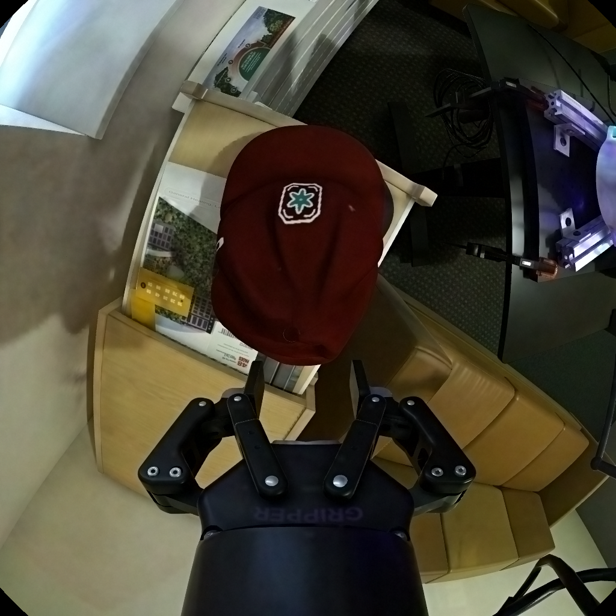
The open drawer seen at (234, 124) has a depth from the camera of 32cm.
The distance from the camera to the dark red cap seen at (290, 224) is 25cm.
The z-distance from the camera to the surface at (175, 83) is 35cm.
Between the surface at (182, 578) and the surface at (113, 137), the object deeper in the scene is the surface at (182, 578).
